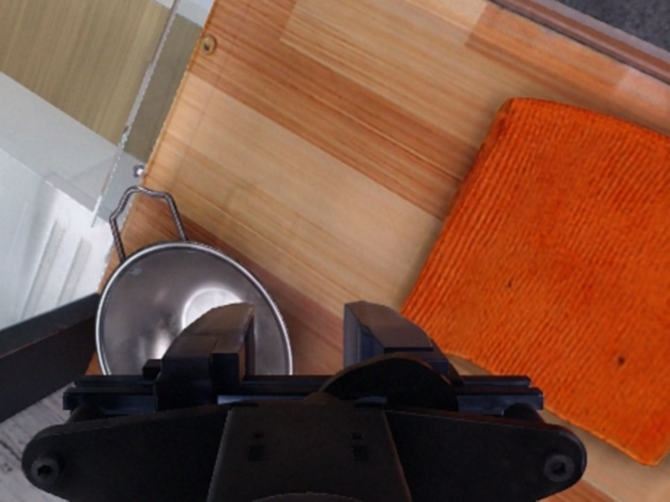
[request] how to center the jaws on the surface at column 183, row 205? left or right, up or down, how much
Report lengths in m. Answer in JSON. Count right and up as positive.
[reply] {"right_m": -0.054, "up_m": 0.027}
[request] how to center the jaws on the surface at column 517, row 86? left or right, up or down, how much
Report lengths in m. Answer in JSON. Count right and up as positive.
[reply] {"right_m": 0.079, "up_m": 0.076}
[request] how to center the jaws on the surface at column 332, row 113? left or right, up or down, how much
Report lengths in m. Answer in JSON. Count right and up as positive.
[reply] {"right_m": 0.013, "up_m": 0.068}
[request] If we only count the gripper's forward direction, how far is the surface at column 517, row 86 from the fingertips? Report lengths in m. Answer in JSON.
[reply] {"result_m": 0.054}
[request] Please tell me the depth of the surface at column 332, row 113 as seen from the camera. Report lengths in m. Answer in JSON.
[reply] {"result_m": 0.240}
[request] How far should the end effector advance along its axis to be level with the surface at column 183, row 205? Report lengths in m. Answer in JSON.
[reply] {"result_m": 0.109}
